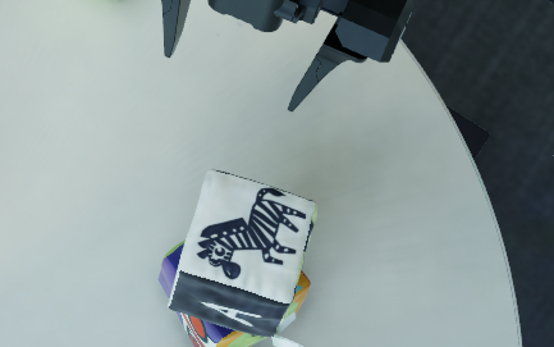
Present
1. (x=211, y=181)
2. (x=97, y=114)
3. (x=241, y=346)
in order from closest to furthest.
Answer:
(x=211, y=181)
(x=241, y=346)
(x=97, y=114)

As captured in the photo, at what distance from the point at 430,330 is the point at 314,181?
0.145 meters

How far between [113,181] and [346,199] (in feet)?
0.585

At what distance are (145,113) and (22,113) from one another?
0.308 feet

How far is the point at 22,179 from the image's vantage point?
134.4 centimetres

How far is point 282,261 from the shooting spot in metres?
1.173

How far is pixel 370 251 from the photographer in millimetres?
1356

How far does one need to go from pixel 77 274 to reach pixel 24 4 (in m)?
0.225

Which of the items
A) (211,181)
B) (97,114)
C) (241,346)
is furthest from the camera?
(97,114)

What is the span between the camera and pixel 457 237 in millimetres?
1368

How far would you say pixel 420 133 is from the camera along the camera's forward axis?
4.577ft

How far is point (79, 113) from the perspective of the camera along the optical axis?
4.490 feet

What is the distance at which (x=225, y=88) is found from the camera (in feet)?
4.559

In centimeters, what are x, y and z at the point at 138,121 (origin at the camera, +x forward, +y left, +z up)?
(137.2, 10.6, 4.0)

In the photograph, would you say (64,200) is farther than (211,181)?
Yes

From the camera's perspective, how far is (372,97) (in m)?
1.401

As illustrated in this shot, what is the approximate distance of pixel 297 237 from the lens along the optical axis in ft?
3.876

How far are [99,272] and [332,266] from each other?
0.574 feet

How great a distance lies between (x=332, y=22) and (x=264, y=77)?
7.4cm

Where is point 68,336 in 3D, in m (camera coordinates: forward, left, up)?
(1.306, 0.153, -0.119)

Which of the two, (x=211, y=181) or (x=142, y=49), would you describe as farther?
(x=142, y=49)

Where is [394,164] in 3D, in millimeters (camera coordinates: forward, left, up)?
(1383, -91, 7)

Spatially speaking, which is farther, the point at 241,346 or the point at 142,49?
the point at 142,49
